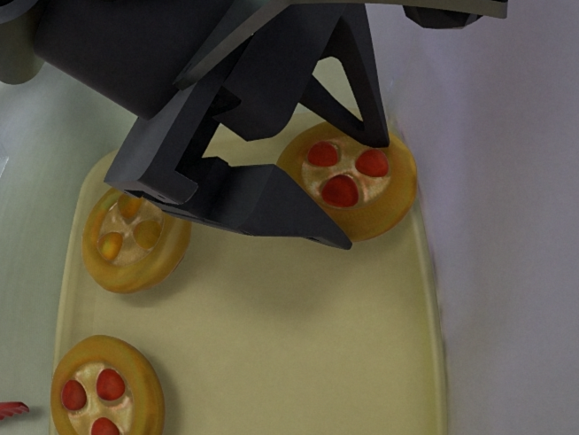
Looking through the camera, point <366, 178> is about 17 centimeters away.
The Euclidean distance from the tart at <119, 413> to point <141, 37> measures 16 centimeters.
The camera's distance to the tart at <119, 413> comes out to 13 centimeters.
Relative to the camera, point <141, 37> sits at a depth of 8 centimeters.
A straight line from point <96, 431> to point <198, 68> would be 16 centimeters long.
